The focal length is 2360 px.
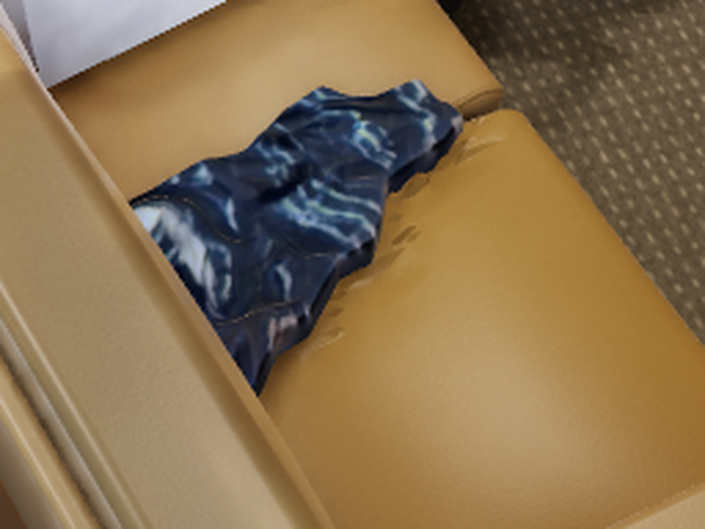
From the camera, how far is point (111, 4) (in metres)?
2.423

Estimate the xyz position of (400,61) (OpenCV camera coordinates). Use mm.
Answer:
(53, -220, 2560)

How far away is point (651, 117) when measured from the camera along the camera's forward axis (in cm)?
315.2

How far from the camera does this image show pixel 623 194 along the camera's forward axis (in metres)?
3.066

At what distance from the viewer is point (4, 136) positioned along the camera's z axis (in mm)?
1933

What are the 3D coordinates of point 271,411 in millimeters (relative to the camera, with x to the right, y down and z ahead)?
(-79, 143, 2299)

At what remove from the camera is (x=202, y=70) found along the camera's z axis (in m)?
2.514

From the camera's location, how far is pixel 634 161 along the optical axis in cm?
310.2

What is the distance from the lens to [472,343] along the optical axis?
234.2cm

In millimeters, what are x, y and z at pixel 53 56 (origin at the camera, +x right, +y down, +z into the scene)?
(-310, -215, 2428)

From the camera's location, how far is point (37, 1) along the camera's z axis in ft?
7.748

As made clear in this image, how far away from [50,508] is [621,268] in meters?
0.764

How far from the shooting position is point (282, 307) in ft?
7.576

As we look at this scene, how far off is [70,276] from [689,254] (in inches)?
52.28
